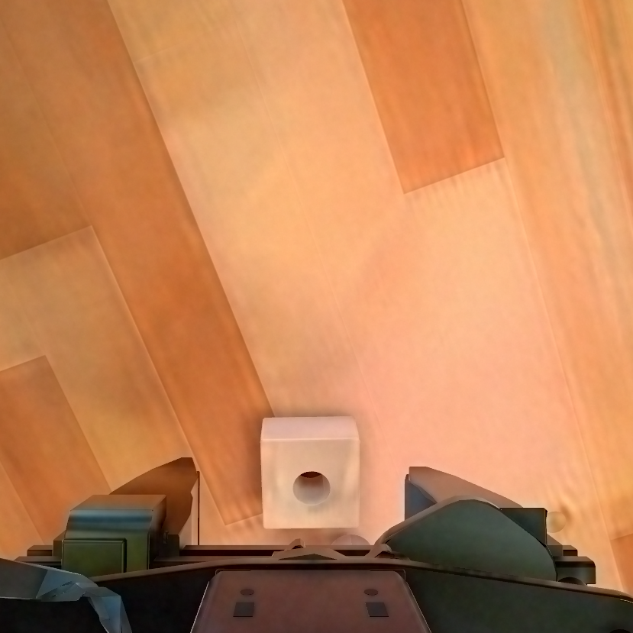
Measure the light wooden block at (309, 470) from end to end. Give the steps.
Actual size ≈ 3.3 cm
Edges: (309, 416), (311, 528)
Apparent size = sqrt((311 - 309)^2 + (528 - 416)^2) = 112 px
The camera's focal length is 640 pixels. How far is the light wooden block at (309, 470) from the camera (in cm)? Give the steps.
Distance from the camera = focal length * actual size / apparent size = 640 * 3.3 / 112 = 18.9 cm
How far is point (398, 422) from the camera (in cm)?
20.4
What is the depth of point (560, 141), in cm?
18.2
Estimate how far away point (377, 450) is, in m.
0.206
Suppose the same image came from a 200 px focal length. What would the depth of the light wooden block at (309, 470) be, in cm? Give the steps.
Distance from the camera = focal length * actual size / apparent size = 200 * 3.3 / 112 = 5.9 cm
